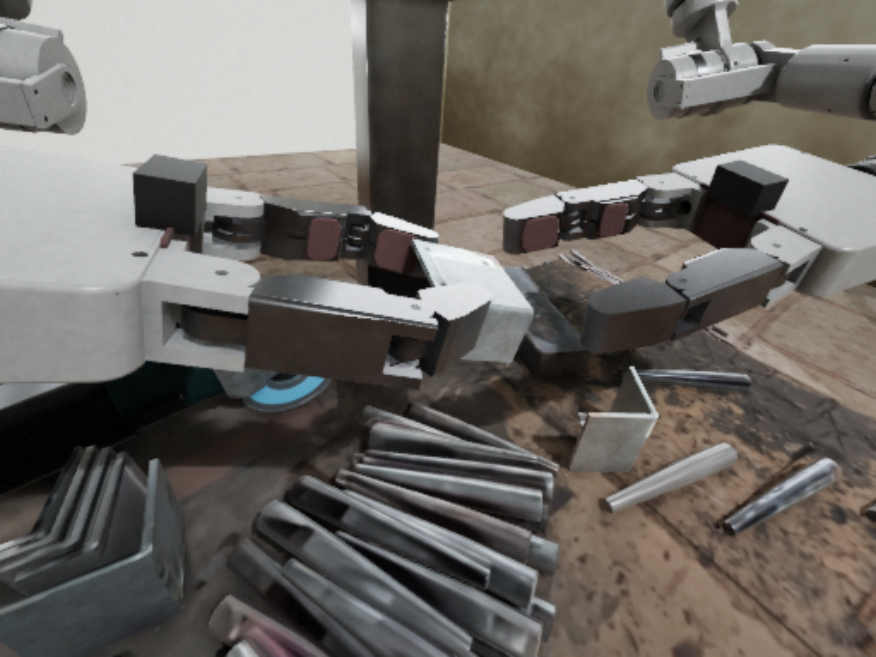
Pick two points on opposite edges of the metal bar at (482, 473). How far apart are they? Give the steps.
Real size ≈ 15.6 cm
Opposite edges: (367, 450), (552, 487)
Apparent size = √((552 - 367)² + (487 - 450)²) = 189 px
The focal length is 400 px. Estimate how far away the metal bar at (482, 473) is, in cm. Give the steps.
Depth = focal length · real size / apparent size = 400 · 15.6 / 189 = 33.0 cm
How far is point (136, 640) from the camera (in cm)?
24.9
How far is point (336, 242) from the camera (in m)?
0.280
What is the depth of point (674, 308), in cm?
23.1
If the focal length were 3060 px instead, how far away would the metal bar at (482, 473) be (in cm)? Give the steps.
Depth = focal length · real size / apparent size = 3060 · 15.6 / 189 = 252.6 cm
